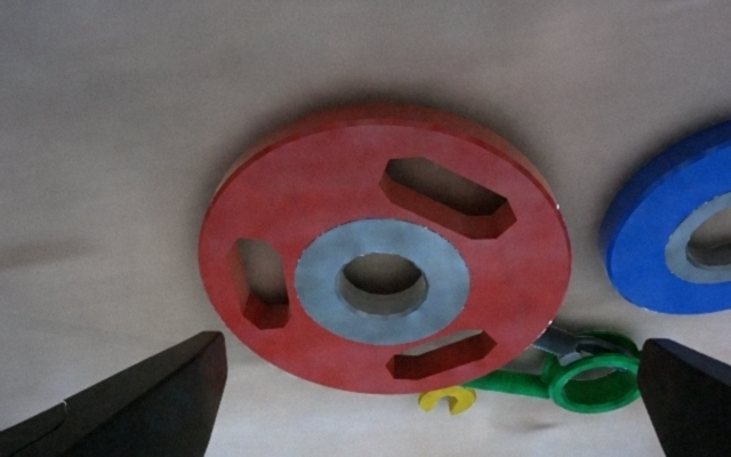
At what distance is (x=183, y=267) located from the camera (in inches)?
6.09

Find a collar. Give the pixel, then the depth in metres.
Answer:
(608, 345), 0.172 metres

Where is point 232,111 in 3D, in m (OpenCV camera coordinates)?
(-0.030, -0.026, 0.122)

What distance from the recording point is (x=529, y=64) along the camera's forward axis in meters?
0.12

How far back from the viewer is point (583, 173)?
0.447ft

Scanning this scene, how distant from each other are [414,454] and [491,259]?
13.4 cm

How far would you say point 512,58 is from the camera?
0.380 ft

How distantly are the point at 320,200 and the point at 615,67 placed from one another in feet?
0.23

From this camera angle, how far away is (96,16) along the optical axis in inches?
4.24

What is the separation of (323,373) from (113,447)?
0.10 m

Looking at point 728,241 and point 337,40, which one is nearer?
point 337,40

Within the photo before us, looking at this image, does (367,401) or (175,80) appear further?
(367,401)

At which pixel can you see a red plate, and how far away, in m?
(332, 184), 0.122 m

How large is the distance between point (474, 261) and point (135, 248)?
9.2cm

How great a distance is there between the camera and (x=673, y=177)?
126 millimetres

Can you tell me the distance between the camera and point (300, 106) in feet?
0.40

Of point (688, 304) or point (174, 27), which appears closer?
point (174, 27)

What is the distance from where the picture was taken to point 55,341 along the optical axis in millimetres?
175

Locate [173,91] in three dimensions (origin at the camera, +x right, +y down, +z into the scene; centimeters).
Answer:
(-4.2, -3.0, 11.9)

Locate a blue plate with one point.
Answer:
(650, 247)
